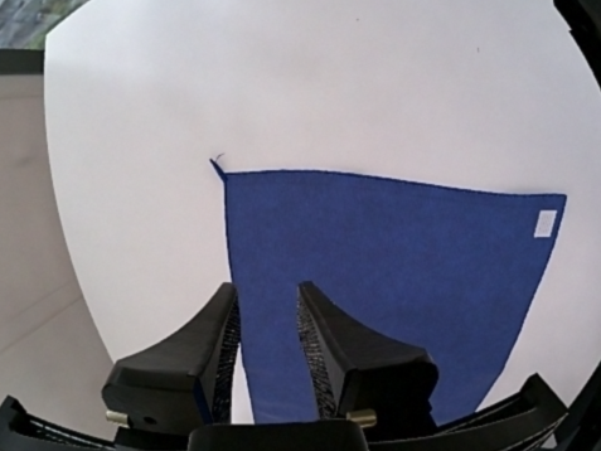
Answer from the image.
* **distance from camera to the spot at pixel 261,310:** 10 inches.
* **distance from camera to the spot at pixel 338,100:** 7 inches.
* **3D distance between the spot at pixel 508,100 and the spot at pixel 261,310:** 11 inches.
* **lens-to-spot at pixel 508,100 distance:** 6 inches.
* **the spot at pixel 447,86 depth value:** 6 inches.
